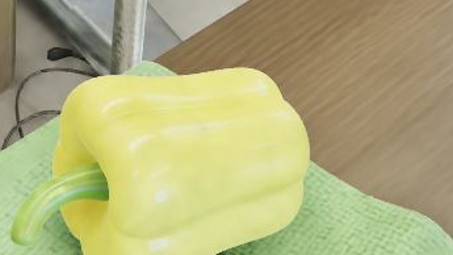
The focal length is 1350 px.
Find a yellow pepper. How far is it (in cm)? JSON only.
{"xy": [163, 138], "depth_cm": 30.6}
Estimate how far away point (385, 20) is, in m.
0.429
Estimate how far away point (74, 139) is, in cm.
32.2
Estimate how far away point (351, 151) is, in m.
0.382
